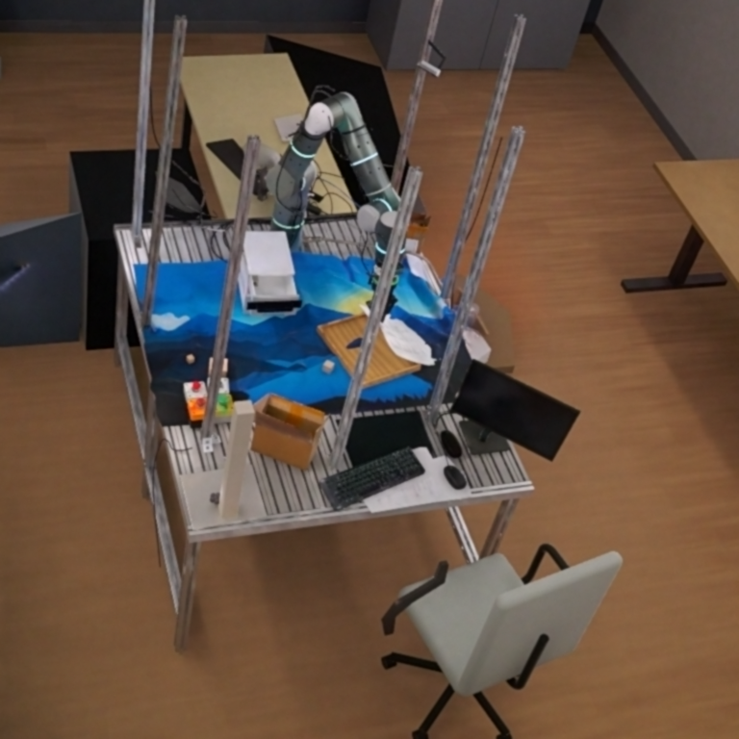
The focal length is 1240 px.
**Let me know the depth of the black keyboard at pixel column 384, row 477.
(A) 7.64 m (B) 4.15 m**
(B)

**Could you estimate how far the point at column 565, row 571 is from the camera?
(A) 2.37 m (B) 3.74 m**
(B)

**Camera-to-monitor at pixel column 525, row 416 range?
(A) 4.19 m (B) 43.20 m (C) 19.85 m (D) 9.12 m**
(A)

**Is the gap between the camera and the paper sheet at pixel column 399, row 344 smaller than 8 m?
(A) No (B) Yes**
(B)

**The white drawer cabinet at pixel column 278, row 277: less than 3 m from camera?
(A) Yes (B) No**
(B)

**Estimate the camera's range to the point at column 205, row 296.
(A) 7.67 m (B) 4.63 m (C) 2.80 m**
(B)

